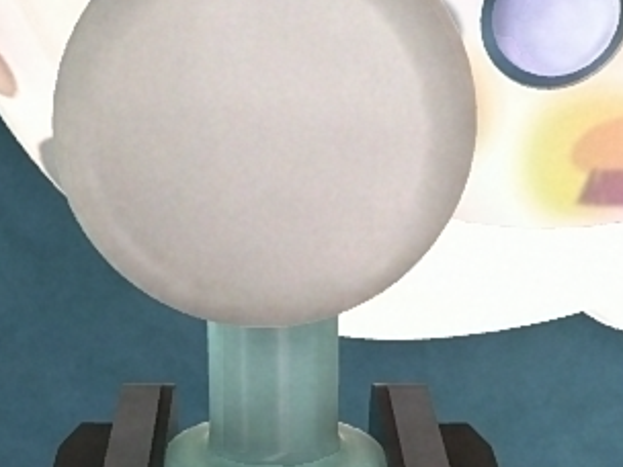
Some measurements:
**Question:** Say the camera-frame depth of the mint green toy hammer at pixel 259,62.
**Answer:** 83mm

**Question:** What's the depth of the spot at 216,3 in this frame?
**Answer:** 82mm

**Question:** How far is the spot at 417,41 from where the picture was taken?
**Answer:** 83mm

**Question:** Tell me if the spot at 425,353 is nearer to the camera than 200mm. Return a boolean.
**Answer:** False

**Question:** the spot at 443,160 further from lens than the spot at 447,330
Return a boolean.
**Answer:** False

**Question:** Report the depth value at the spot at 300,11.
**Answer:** 82mm

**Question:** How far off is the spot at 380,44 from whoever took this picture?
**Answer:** 83mm

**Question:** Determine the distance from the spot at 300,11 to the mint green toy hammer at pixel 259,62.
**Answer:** 5mm

